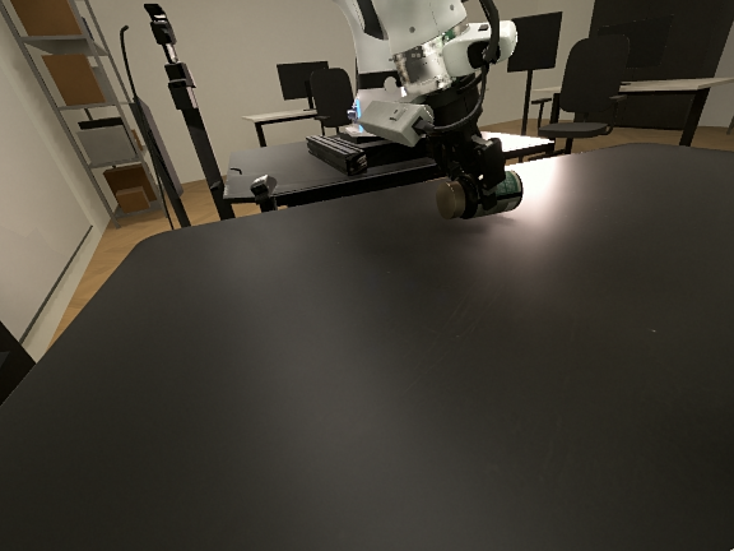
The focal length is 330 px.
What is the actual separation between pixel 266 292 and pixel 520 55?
5.385 feet

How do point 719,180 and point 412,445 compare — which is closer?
point 412,445

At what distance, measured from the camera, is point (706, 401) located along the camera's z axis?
0.703 ft

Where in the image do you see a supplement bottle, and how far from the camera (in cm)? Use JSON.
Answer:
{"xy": [512, 185], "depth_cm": 46.7}

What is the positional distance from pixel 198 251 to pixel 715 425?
61.8 centimetres

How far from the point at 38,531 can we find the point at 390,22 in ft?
1.584

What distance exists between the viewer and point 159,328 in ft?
1.234

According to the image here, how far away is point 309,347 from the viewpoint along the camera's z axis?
12.48 inches

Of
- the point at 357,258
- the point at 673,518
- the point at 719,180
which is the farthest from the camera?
the point at 719,180

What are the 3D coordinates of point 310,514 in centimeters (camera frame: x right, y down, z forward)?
(-3.1, 13.7, 19.3)

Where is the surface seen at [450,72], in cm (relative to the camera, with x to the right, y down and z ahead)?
(9.0, -21.5, 34.9)

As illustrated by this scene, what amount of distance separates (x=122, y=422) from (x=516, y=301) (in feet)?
1.179

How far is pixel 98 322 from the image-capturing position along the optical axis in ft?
1.323

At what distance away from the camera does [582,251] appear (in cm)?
40.6

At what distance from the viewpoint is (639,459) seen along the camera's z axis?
18.9 centimetres

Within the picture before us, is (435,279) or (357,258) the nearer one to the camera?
(435,279)

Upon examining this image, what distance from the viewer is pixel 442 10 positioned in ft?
1.064

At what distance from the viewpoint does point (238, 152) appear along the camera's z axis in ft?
4.325
